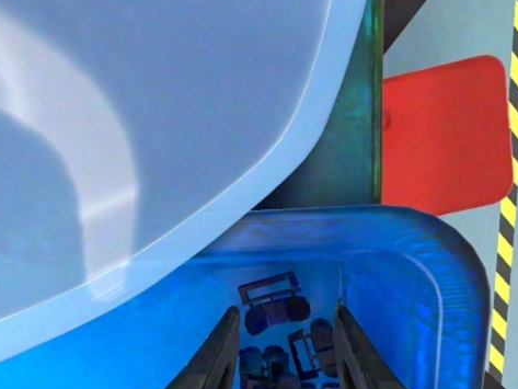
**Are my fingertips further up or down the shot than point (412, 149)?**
down

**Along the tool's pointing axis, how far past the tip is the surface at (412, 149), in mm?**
319 mm

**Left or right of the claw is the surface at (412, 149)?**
right

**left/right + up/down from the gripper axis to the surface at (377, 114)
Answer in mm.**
right: 38 mm, up: 75 mm

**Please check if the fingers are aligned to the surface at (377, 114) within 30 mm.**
no

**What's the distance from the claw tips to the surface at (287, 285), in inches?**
0.5 in

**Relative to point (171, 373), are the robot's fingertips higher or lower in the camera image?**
higher

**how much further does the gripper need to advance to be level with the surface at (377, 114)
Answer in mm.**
46 mm

